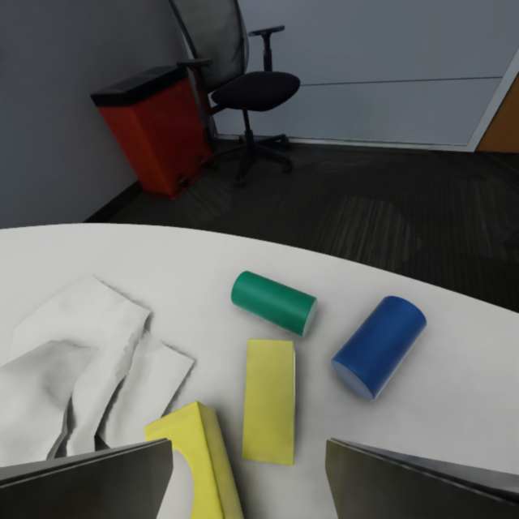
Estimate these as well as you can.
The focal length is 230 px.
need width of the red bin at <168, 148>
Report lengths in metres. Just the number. 0.583
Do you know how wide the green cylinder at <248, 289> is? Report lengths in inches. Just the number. 1.2
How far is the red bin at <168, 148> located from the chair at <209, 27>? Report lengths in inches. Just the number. 27.8
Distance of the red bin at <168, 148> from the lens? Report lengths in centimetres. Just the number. 146.9
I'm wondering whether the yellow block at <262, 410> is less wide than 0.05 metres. yes
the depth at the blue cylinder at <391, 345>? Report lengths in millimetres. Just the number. 134
